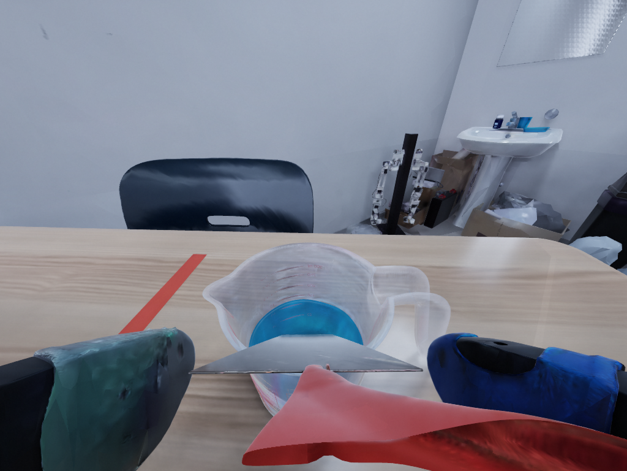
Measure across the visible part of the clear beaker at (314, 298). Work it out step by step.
True size ≈ 13.7 cm
Edges: (202, 294), (448, 303)
Apparent size = sqrt((448 - 202)^2 + (303 - 294)^2) = 246 px
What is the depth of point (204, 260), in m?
0.271
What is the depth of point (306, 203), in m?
0.436
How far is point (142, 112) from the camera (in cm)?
69.3
